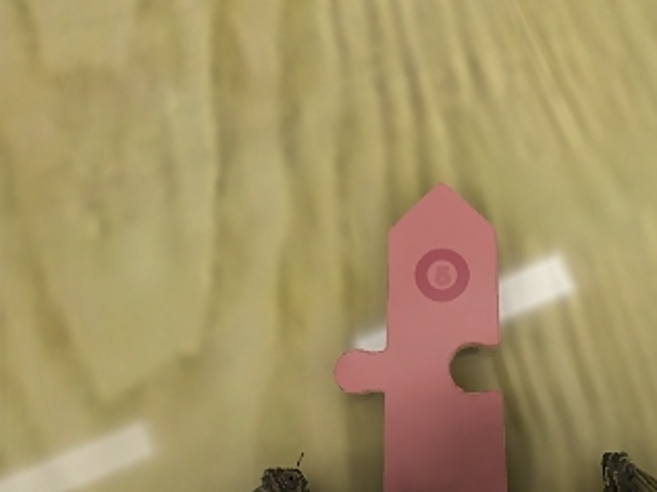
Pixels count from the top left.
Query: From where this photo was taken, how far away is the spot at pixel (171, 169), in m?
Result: 0.124 metres.
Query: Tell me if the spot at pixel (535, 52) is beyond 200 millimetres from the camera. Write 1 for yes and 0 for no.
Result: 0
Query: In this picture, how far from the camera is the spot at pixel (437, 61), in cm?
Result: Somewhere near 12.0 centimetres.
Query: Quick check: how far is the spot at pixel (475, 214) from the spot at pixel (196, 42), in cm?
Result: ~7.7 centimetres
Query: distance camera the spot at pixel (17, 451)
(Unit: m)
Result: Roughly 0.112 metres.
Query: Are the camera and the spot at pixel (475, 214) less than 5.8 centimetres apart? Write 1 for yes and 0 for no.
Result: 0
